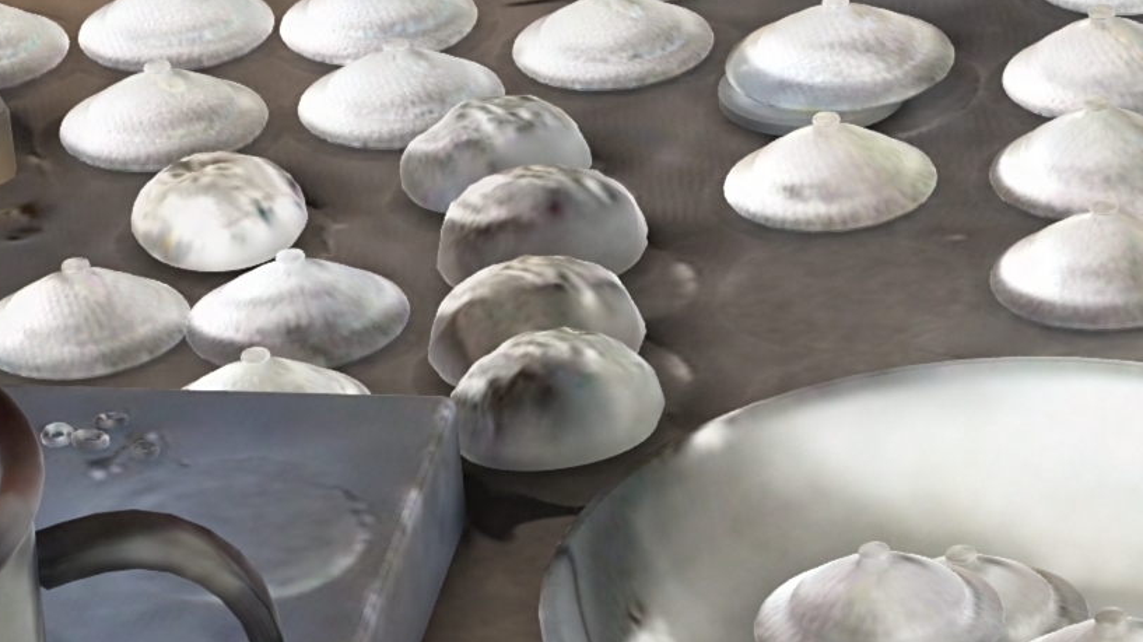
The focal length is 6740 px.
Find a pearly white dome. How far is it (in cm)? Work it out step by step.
Position in the image: (193, 203)
Opposite edges: (132, 211), (306, 211)
Size in the image = 306 - 132 = 174 px
Actual size ≈ 2.4 cm
Depth = focal length * actual size / size in the image = 6740 * 2.4 / 174 = 93.0 cm
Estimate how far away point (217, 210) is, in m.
0.906
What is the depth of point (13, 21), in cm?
97.0
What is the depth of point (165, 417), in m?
0.832
